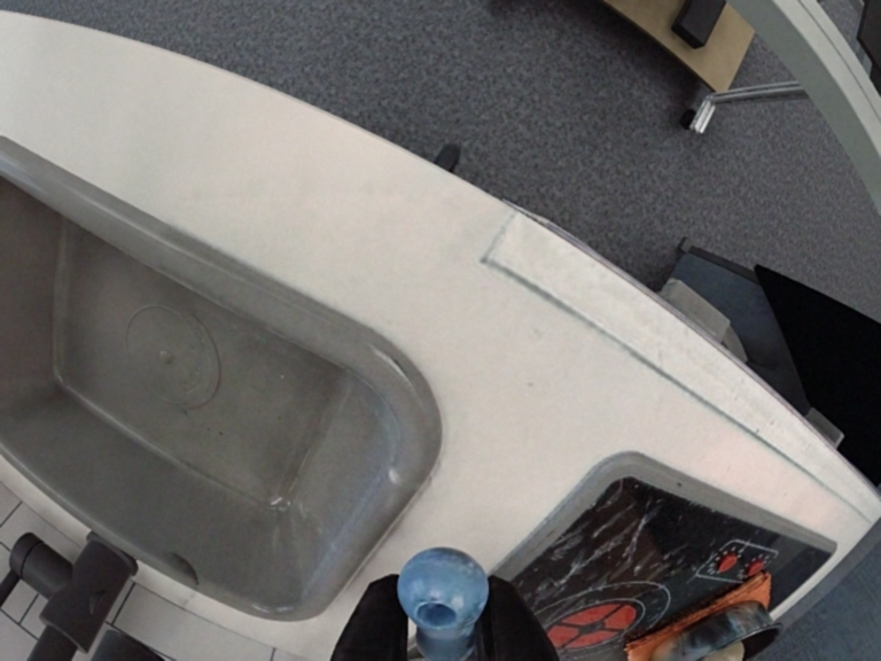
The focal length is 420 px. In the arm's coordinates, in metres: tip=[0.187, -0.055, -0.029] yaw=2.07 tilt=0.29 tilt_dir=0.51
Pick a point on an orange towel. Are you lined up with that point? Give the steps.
Orange towel: at (757, 589)
Spot straight below the gripper: (442, 521)
Offset right in the picture ≈ 0.194 m
Offset up in the picture ≈ -0.092 m
Picture right, in the arm's axes = (cos(yaw), sin(yaw)) = (cos(2.07), sin(2.07)) = (-0.479, 0.878)
Picture up, in the arm's axes = (-sin(yaw), cos(yaw)) = (-0.878, -0.479)
Move = offset right * picture right + offset up * picture up = 0.194 * (-0.479, 0.878) + (-0.092) * (-0.878, -0.479) = (-0.012, 0.214) m
Target = tip + move = (0.187, -0.055) + (-0.012, 0.214) = (0.175, 0.159) m
Distance to move = sqrt((-0.012)^2 + 0.214^2) = 0.214 m
Lined up (within 0.02 m)? 0.214 >= 0.02, so no
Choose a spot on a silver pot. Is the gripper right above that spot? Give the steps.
Silver pot: at (719, 629)
Spot straight below the gripper: (442, 521)
Offset right in the picture ≈ 0.162 m
Offset up in the picture ≈ -0.103 m
Picture right, in the arm's axes = (cos(yaw), sin(yaw)) = (cos(2.07), sin(2.07)) = (-0.479, 0.878)
Picture up, in the arm's axes = (-sin(yaw), cos(yaw)) = (-0.878, -0.479)
Move = offset right * picture right + offset up * picture up = 0.162 * (-0.479, 0.878) + (-0.103) * (-0.878, -0.479) = (0.013, 0.192) m
Target = tip + move = (0.187, -0.055) + (0.013, 0.192) = (0.200, 0.137) m
Distance to move = sqrt(0.013^2 + 0.192^2) = 0.192 m
Lined up (within 0.02 m)? 0.192 >= 0.02, so no
